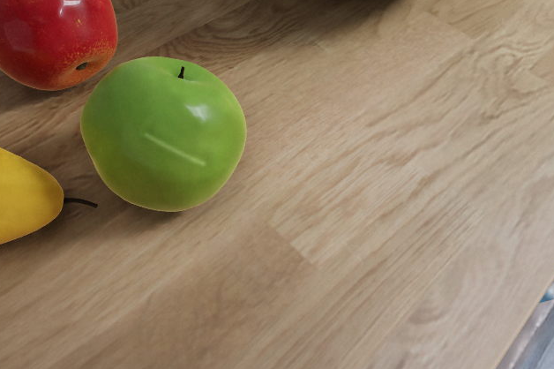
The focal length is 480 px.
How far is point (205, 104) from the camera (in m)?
0.223
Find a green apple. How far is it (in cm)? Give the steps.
Position in the image: (130, 116)
Edges: (94, 87), (229, 177)
Size in the image = √((229 - 94)² + (177 - 87)²) = 162 px
True size ≈ 7.6 cm
Distance = focal length × true size / size in the image = 480 × 7.6 / 162 = 22.5 cm
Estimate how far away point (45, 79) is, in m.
0.284
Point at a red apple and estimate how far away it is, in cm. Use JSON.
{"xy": [66, 41], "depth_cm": 27.3}
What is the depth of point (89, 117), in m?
0.223
